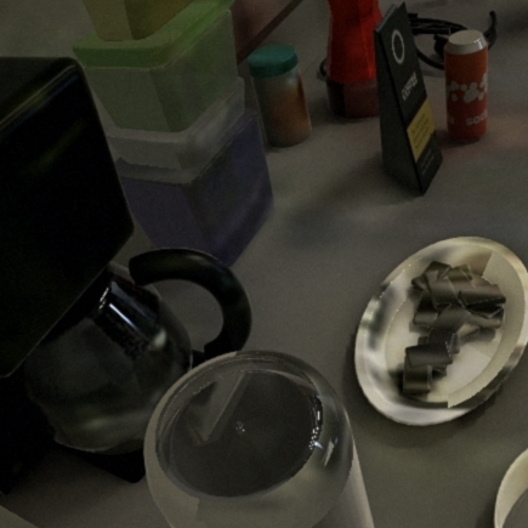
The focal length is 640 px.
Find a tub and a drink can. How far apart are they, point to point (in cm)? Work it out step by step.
Tub: pixel (163, 80), depth ≈ 56.6 cm
Drink can: pixel (461, 74), depth ≈ 71.3 cm
Difference across the image ≈ 32.2 cm
Depth difference = 71.3 − 56.6 = 14.7 cm
Total distance = √(difference across the image² + depth difference²) = √(32.2² + 14.7²) = 35.4 cm
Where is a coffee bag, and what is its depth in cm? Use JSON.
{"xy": [412, 107], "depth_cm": 67.6}
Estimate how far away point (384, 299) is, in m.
0.597
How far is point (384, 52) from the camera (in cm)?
62.2
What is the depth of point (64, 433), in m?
0.503
